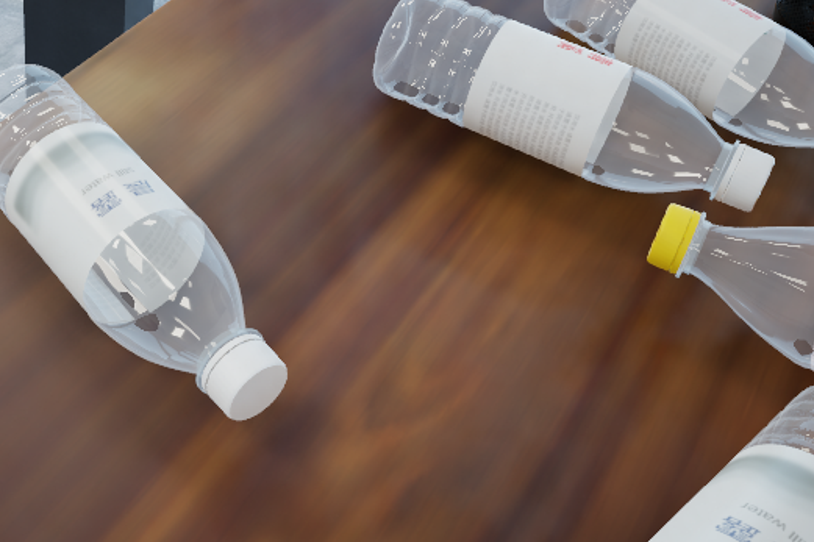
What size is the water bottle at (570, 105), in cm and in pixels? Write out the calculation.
True span ≈ 18.8 cm
Edges: (384, 26), (726, 172)
Span in pixels = √((726 − 384)² + (172 − 26)²) = 372 px
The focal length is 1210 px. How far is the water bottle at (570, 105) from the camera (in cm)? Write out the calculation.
Distance = focal length × true span / span in pixels = 1210 × 18.8 / 372 = 61.2 cm
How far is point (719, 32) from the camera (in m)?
0.669
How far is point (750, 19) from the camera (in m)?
0.671
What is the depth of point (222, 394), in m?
0.476
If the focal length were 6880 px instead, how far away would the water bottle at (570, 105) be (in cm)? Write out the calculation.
Distance = focal length × true span / span in pixels = 6880 × 18.8 / 372 = 347.7 cm
